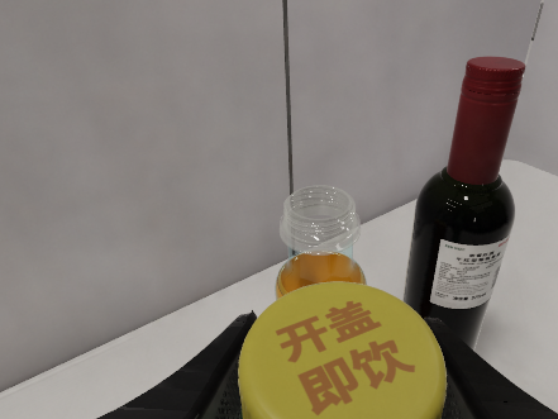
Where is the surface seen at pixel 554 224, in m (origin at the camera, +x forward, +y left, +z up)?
(0.461, -0.332, -0.018)

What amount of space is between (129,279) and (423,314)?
9.52 inches

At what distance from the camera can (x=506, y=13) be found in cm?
47.1

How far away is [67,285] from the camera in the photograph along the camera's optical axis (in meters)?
0.329

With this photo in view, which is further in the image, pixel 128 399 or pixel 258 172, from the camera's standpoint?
pixel 258 172

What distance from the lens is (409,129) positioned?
466 mm

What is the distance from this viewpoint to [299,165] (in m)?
0.395

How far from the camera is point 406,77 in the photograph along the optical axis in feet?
1.391

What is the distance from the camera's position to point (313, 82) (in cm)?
36.0

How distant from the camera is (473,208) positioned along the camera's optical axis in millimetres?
227

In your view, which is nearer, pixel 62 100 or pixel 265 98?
pixel 62 100

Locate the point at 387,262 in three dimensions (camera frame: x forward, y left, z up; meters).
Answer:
(0.429, -0.118, -0.058)

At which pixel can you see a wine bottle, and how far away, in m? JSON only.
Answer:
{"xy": [473, 244], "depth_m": 0.233}

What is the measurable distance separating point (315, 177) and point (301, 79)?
10.5cm

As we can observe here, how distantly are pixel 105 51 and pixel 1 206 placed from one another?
12.3cm

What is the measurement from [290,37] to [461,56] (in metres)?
0.247

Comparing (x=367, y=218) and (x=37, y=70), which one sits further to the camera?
(x=367, y=218)

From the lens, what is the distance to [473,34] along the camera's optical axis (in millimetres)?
455
